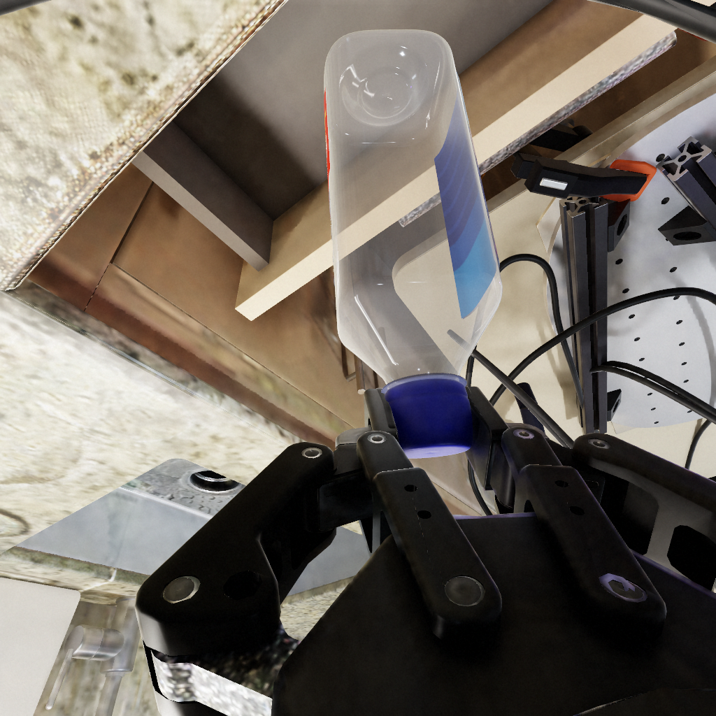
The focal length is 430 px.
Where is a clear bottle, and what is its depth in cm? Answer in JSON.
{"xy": [413, 283], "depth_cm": 14.1}
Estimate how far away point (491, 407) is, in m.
0.15
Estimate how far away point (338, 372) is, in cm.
64.4
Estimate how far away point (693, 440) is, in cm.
64.0
